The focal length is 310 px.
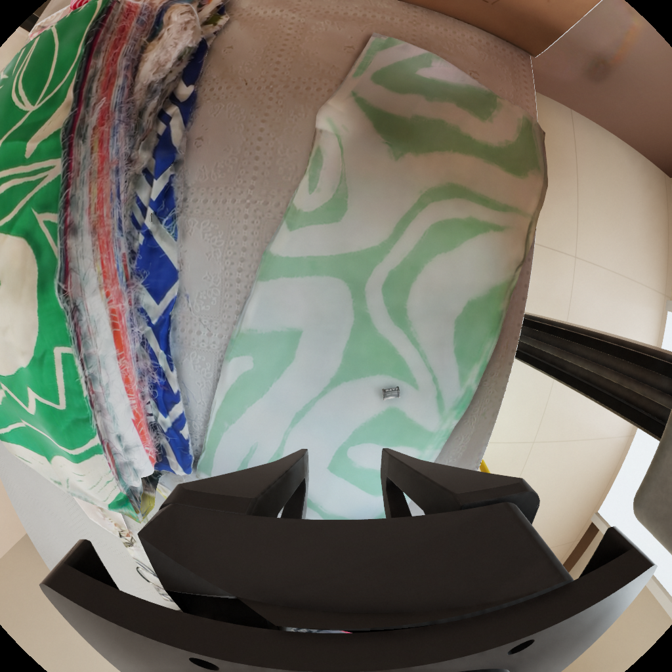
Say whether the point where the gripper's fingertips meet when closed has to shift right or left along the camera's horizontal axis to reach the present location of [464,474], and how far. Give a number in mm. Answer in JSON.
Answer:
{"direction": "right", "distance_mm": 27}

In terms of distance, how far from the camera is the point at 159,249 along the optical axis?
242mm

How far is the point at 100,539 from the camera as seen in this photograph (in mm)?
335

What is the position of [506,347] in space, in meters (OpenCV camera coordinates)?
(0.160, 0.011, 0.255)

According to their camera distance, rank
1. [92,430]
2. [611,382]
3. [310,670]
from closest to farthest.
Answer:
[310,670], [92,430], [611,382]

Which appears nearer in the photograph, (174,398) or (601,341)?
(174,398)

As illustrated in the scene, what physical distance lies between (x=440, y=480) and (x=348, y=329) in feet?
0.63

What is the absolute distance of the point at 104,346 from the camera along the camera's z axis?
0.677 ft

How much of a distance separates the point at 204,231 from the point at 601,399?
523 millimetres

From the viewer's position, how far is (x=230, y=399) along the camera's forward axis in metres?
0.27

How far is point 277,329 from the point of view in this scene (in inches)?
9.93

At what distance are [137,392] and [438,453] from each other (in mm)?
297

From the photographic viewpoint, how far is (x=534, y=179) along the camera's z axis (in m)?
0.22

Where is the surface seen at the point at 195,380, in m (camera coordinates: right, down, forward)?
(-0.134, 0.042, 0.268)

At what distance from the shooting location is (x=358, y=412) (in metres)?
0.26

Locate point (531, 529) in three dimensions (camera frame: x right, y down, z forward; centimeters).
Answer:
(3.3, 3.3, 3.7)

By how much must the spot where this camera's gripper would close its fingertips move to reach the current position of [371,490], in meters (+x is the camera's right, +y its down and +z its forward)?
(0.032, 0.103, 0.158)

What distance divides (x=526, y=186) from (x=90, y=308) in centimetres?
39.0

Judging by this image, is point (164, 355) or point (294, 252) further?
point (164, 355)

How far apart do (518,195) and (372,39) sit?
0.21 meters

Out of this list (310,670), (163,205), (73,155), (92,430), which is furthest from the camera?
(163,205)

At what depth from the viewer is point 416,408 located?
10.22 inches

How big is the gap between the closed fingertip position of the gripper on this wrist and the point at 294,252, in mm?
175

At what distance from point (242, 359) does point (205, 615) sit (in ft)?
0.73

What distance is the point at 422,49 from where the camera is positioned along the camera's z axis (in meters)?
0.20

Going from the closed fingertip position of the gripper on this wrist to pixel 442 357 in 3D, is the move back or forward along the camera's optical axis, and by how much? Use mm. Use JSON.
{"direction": "forward", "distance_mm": 127}

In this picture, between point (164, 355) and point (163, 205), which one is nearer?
point (163, 205)
